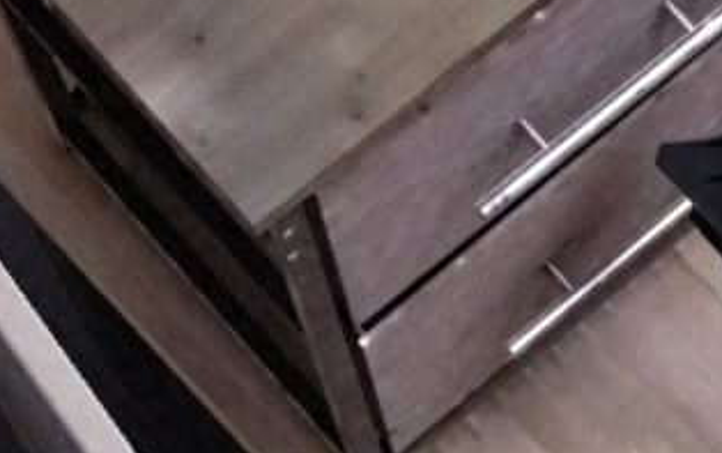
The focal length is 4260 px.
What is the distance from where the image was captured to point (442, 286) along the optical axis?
2.23 meters

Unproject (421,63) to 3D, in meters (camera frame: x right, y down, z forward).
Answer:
(0.029, -0.077, 2.013)

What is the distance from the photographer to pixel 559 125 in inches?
85.76

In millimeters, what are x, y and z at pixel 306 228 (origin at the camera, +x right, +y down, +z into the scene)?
(-26, 1, 2043)

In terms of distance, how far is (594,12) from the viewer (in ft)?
6.83

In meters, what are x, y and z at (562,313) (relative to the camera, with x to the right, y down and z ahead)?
(0.109, 0.047, 2.310)

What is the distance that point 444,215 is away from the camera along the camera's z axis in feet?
7.10

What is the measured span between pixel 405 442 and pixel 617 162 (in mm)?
226

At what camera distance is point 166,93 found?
6.631 ft

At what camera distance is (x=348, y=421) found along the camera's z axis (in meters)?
2.30

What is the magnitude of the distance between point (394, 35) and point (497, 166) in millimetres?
164

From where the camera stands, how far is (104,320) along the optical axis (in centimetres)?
310.7

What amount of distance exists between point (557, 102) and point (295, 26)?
0.18 metres

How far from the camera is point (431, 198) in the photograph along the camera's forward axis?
6.989 feet

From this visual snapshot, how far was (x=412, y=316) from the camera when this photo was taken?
223.4 cm

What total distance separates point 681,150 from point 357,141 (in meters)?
0.26
